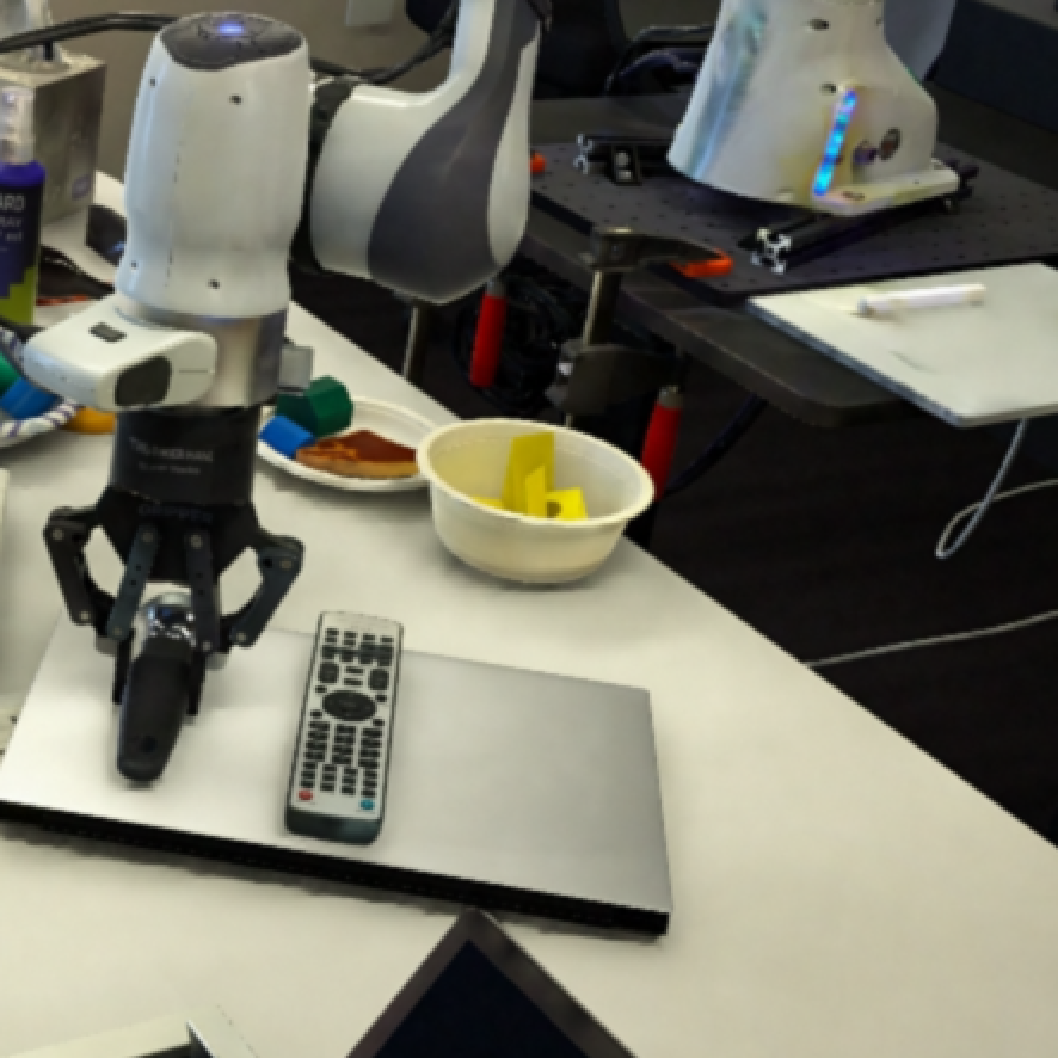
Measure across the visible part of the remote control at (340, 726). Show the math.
Real span: about 4.8 cm
Edges: (301, 720), (391, 735)
Span in the image = sqrt((391 - 301)^2 + (735 - 720)^2) = 91 px
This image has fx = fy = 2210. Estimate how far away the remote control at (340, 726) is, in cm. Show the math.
Distance = focal length * real span / span in the image = 2210 * 4.8 / 91 = 116.6 cm
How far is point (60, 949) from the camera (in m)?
1.04
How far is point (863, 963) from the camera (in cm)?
110.5
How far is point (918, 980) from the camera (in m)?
1.10
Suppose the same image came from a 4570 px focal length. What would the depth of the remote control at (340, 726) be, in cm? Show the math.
Distance = focal length * real span / span in the image = 4570 * 4.8 / 91 = 241.1 cm
